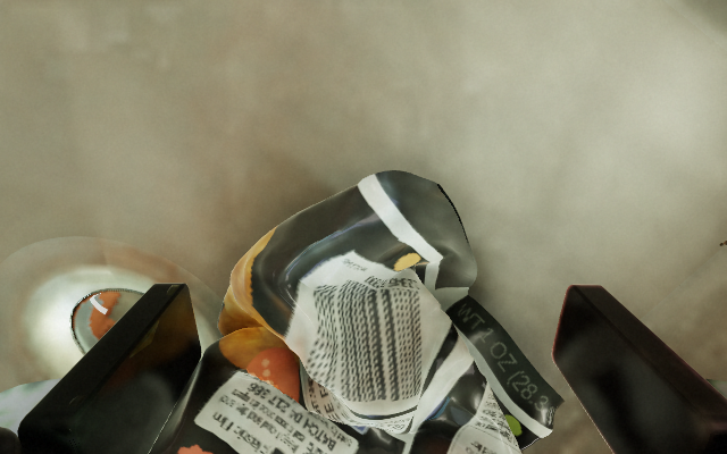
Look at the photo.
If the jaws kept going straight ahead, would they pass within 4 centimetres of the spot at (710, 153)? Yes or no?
no

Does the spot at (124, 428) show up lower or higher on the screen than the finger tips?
lower

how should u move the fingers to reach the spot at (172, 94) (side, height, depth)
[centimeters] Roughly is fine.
5 to the left, 5 up, 1 forward

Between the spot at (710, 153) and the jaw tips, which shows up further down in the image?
the jaw tips

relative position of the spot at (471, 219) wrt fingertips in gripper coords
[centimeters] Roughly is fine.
3 to the right, 2 up, 1 forward

